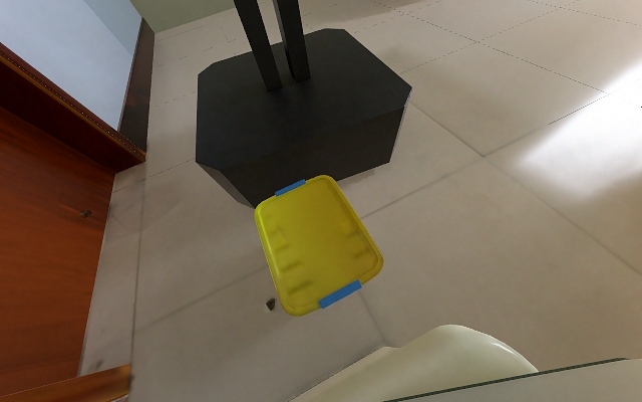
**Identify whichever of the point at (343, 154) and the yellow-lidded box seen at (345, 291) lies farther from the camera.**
the point at (343, 154)

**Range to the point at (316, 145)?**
476 mm

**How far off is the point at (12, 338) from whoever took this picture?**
409 mm

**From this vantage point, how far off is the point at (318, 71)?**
608 mm

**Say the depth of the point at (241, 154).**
460 mm

